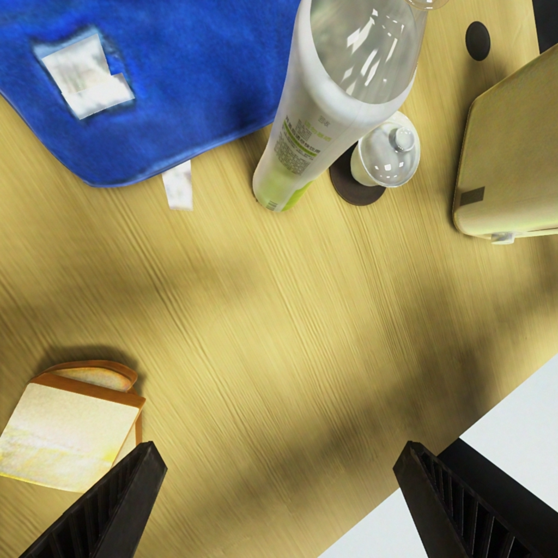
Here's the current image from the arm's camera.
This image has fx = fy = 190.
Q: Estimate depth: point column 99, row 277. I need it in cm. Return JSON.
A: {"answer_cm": 21.0}
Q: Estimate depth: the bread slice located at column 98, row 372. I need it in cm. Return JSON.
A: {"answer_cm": 19.1}
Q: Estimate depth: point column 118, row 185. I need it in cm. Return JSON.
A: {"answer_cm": 20.3}
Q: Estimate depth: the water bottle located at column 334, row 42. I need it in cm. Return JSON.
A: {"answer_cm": 7.3}
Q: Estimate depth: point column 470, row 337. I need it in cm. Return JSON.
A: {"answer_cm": 36.5}
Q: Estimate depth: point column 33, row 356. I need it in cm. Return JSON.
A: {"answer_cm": 20.1}
